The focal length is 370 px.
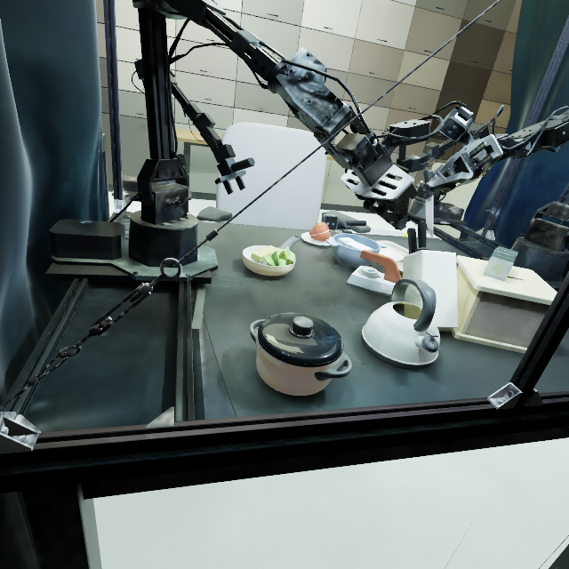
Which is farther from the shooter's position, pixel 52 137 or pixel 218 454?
pixel 52 137

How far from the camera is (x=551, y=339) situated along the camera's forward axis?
0.443 meters

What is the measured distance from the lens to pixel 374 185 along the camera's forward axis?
56.4 cm

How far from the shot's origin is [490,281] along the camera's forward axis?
0.639 metres

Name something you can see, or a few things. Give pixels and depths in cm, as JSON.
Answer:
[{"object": "beige frying pan", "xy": [256, 266], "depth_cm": 76.1}, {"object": "dark pot lid", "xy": [310, 334], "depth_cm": 47.5}, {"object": "green slotted block", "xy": [493, 268], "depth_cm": 65.0}, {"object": "toy iron", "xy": [360, 276], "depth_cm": 79.4}, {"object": "white kettle", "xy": [399, 334], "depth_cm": 55.1}]

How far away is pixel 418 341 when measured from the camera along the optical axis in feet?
1.768

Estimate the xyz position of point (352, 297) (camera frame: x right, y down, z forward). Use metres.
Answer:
(0.139, 0.026, 0.754)

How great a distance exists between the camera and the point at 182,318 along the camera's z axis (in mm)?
561

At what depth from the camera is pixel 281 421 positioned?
41.5 cm

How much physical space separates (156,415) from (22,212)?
0.959 ft

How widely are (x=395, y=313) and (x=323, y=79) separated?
0.350 metres

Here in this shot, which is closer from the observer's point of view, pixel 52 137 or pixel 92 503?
pixel 92 503

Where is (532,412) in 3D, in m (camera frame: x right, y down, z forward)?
(0.341, 0.176, 0.508)

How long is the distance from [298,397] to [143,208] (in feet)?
1.414

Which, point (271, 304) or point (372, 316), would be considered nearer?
point (372, 316)

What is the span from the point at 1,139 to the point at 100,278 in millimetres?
311

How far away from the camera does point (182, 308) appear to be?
588 millimetres

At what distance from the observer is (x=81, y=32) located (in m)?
0.670
